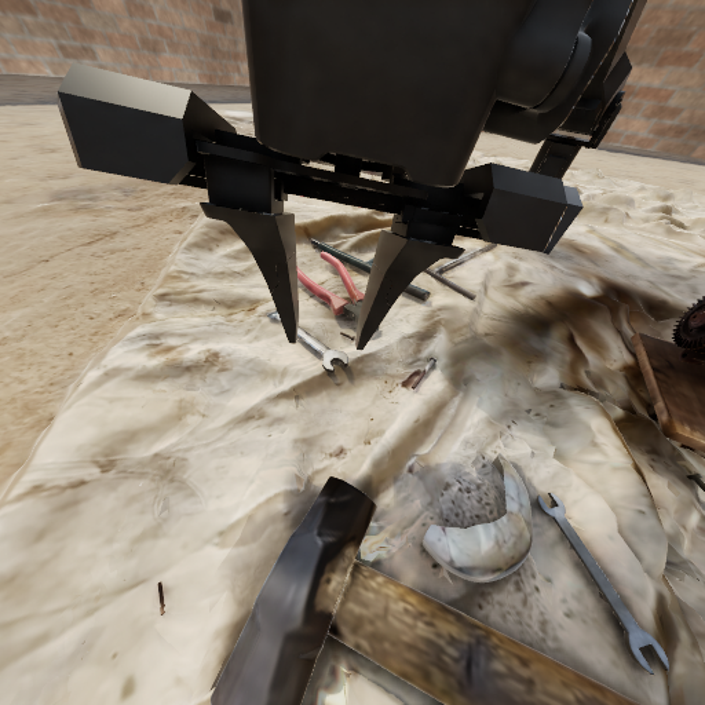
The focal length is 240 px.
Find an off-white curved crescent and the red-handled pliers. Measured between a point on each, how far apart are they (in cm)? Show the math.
Off-white curved crescent: pixel (497, 541), depth ≈ 14.4 cm
Red-handled pliers: pixel (322, 295), depth ≈ 29.8 cm
Offset in the image plane ≈ 22.3 cm
Depth offset = 29.8 − 14.4 = 15.4 cm
Distance = √(offset in the image plane² + depth offset²) = √(22.3² + 15.4²) = 27.1 cm
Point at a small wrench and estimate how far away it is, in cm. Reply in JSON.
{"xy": [629, 636], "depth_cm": 13.2}
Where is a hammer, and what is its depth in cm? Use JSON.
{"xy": [353, 602], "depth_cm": 12.4}
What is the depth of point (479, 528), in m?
0.148
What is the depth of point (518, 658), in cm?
11.5
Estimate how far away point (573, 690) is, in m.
0.109
